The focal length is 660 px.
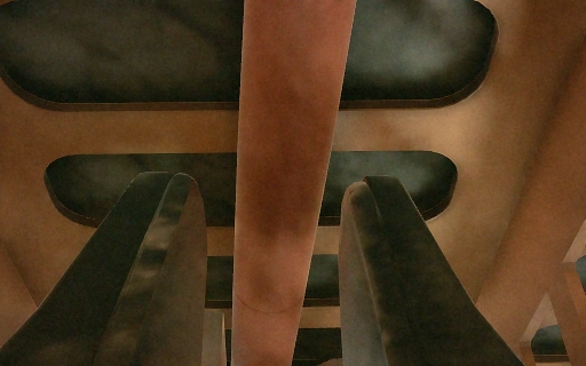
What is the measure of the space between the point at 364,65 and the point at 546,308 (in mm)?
42

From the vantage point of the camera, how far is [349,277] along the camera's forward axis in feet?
0.22

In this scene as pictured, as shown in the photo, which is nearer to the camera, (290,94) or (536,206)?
(290,94)

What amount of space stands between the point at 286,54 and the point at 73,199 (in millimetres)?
54

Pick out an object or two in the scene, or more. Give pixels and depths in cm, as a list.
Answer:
- thin salmon-pink stick [291, 78]: 6.5 cm

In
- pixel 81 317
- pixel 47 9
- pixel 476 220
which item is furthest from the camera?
pixel 476 220

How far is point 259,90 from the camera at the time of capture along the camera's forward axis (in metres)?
0.07

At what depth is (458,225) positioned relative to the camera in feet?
0.33

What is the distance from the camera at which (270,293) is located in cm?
9.4

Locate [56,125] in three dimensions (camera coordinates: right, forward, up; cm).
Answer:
(-3.0, 8.4, 0.7)

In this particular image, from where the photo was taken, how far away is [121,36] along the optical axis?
0.08m

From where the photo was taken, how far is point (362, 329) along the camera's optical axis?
58mm

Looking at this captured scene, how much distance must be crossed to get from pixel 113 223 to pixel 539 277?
0.06m

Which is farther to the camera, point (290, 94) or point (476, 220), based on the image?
point (476, 220)

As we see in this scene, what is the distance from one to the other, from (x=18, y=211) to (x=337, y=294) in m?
0.06

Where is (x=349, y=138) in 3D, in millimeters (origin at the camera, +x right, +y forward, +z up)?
(7, 87, 6)

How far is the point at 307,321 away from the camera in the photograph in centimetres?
12.2

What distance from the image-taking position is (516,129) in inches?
3.40
